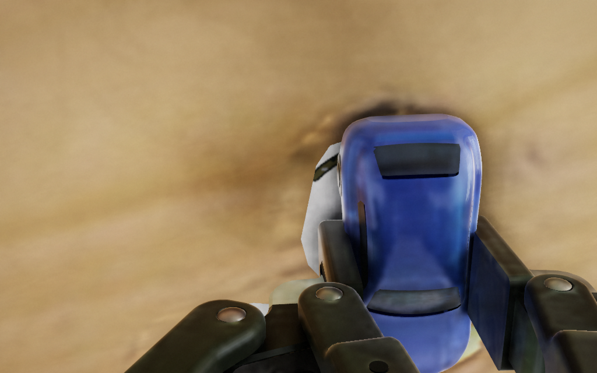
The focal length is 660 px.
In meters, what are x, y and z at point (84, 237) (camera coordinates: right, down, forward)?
(-0.054, 0.013, 0.167)

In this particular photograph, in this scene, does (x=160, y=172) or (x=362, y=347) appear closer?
(x=362, y=347)

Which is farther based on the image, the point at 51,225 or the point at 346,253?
the point at 51,225

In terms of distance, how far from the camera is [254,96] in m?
0.157

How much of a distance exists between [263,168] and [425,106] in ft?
0.139

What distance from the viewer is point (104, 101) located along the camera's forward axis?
0.156 metres

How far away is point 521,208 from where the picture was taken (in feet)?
0.554

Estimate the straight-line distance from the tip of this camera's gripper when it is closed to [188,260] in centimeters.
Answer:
5.5

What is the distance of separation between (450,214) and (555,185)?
4.0cm

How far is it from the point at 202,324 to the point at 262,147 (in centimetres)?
5.9

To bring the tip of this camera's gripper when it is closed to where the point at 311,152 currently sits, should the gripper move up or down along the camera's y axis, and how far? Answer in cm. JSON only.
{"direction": "up", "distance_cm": 2.5}

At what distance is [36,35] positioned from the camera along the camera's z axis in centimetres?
15.0

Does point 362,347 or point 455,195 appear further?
point 455,195

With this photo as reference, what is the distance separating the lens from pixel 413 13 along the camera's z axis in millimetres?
152

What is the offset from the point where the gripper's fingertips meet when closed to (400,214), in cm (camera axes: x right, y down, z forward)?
(-0.4, -1.1, -2.7)

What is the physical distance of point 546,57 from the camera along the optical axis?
0.156m

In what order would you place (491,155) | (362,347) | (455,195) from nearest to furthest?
(362,347) → (455,195) → (491,155)

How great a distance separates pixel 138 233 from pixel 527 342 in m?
0.096

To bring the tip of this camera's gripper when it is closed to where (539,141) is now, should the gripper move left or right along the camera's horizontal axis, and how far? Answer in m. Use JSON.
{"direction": "right", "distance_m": 0.034}

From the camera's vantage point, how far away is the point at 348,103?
158 mm

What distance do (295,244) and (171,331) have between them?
0.062 m

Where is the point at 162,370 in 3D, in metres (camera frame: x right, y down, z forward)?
(-0.021, 0.028, 0.101)

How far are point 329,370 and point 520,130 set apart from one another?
0.295ft

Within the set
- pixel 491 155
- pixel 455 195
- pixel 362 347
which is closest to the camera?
pixel 362 347

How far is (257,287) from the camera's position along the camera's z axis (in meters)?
0.174

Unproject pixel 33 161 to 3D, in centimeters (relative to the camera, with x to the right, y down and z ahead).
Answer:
(-6.5, -0.6, 16.0)

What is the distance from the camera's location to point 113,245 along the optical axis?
16.9 cm
